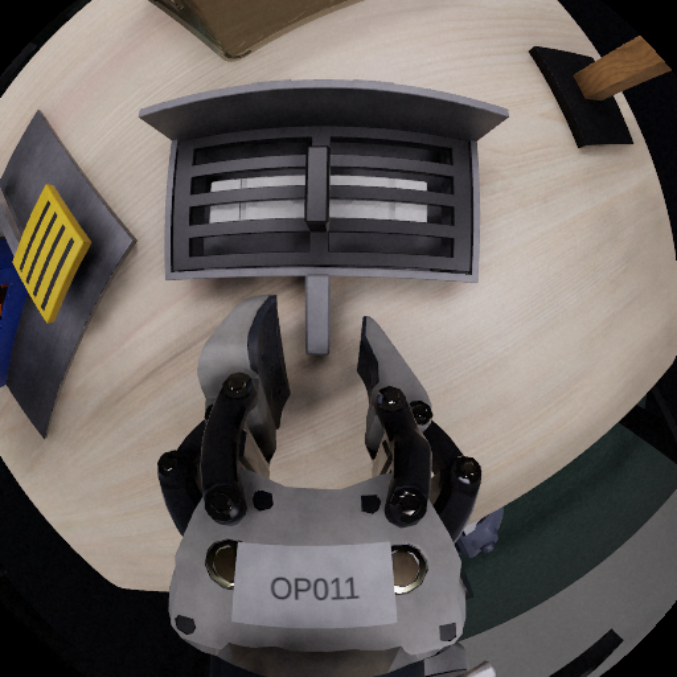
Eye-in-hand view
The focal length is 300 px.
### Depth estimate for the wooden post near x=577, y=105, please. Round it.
Maybe 0.10 metres.

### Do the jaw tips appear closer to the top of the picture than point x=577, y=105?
No.

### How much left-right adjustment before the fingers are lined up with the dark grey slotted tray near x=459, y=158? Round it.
Looks like 0.06 metres right.

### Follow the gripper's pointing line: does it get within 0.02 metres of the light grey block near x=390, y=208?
no

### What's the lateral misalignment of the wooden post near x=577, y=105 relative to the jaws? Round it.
0.17 metres right, more or less.

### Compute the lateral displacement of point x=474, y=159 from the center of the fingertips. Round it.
Probably 0.07 metres right.

